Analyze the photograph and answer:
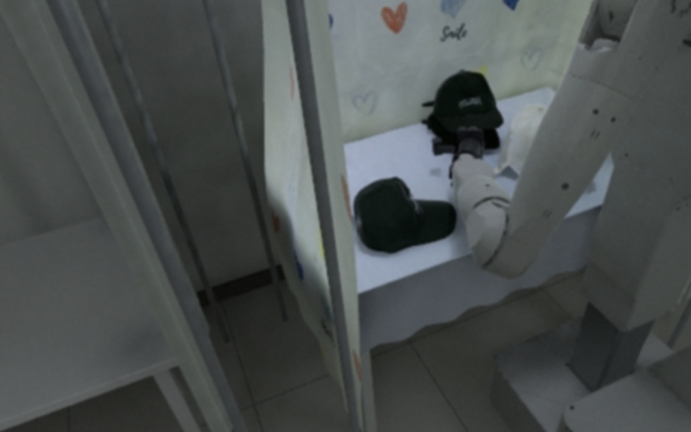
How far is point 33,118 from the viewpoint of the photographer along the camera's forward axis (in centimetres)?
127.5

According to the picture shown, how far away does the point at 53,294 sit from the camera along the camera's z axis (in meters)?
1.208

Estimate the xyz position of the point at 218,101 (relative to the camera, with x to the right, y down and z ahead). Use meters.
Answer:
(-0.408, -0.366, 1.707)

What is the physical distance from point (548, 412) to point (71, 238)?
1.357 meters

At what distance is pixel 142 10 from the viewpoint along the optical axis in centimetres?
148.6

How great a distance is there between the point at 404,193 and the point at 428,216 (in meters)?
0.087

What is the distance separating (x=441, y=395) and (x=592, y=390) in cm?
49.4

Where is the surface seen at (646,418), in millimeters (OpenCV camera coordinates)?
(698, 471, 1166)

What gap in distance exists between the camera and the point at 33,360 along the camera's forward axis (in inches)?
41.79

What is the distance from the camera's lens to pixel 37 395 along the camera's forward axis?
39.06 inches

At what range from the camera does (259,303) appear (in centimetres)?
213.8

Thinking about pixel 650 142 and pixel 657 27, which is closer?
pixel 657 27

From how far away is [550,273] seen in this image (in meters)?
1.380

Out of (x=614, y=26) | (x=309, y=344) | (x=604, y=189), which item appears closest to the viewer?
(x=614, y=26)

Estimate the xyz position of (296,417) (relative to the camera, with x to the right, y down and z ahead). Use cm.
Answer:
(-16.4, 67.4, 171.5)

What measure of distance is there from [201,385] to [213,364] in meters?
0.154

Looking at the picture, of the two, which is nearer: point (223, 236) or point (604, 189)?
point (604, 189)

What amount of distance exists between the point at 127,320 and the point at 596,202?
1.150m

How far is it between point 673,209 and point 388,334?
65.9 centimetres

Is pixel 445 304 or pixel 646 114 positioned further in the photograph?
pixel 445 304

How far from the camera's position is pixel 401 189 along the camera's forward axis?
1230 millimetres

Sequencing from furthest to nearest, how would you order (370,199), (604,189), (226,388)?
(604,189)
(370,199)
(226,388)

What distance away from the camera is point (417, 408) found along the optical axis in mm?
1698
